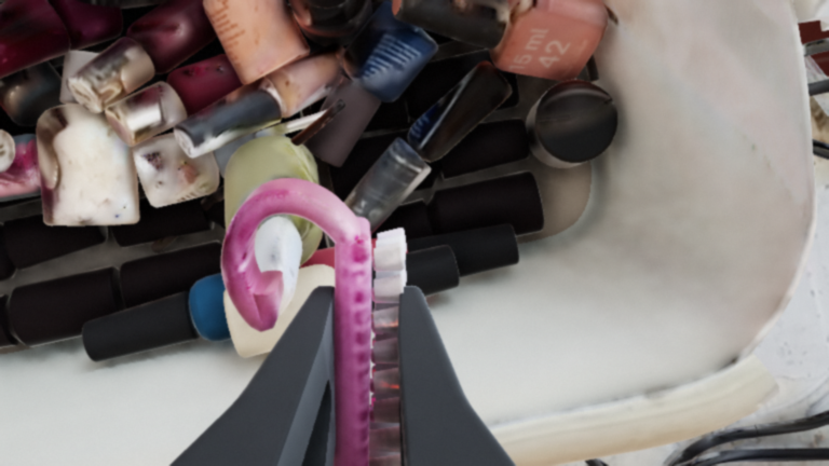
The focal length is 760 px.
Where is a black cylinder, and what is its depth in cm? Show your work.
Position in the image: (575, 118)
Edges: (538, 158), (605, 91)
Size in the image = √((605 - 538)² + (158 - 91)²) = 95 px
Physical size ≈ 3.5 cm
Distance from the camera = focal length · physical size / size in the image = 760 · 3.5 / 95 = 28.0 cm
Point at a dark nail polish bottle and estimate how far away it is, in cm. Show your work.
Position in the image: (476, 99)
Edges: (410, 128), (440, 158)
Size in the image = √((440 - 410)² + (158 - 128)²) = 42 px
Physical size ≈ 1.5 cm
Distance from the camera = focal length · physical size / size in the image = 760 · 1.5 / 42 = 27.1 cm
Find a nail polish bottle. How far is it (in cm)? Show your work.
Position in the image: (141, 125)
Edges: (114, 130), (233, 65)
Size in the image = √((233 - 114)² + (130 - 65)²) = 136 px
Physical size ≈ 4.5 cm
Distance from the camera = focal length · physical size / size in the image = 760 · 4.5 / 136 = 25.1 cm
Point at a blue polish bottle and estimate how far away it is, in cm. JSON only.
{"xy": [188, 323], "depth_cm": 26.3}
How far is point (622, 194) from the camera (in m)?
0.28
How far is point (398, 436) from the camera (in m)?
0.12
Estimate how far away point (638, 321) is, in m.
0.20
